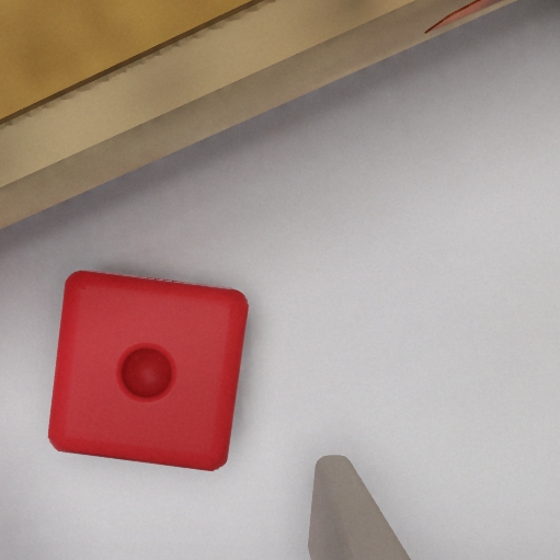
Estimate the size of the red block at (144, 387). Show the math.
Real size ≈ 3.3 cm
Opposite edges: (135, 461), (158, 278)
Size in pixels = √((158 − 135)² + (461 − 278)²) = 184 px
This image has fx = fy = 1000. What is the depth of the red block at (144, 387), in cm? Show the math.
Depth = focal length × real size ÷ size in pixels = 1000 × 3.3 ÷ 184 = 17.9 cm
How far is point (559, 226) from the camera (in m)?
0.20
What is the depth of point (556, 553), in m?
0.21
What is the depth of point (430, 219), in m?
0.21
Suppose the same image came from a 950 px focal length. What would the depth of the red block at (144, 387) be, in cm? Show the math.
Depth = focal length × real size ÷ size in pixels = 950 × 3.3 ÷ 184 = 17.0 cm
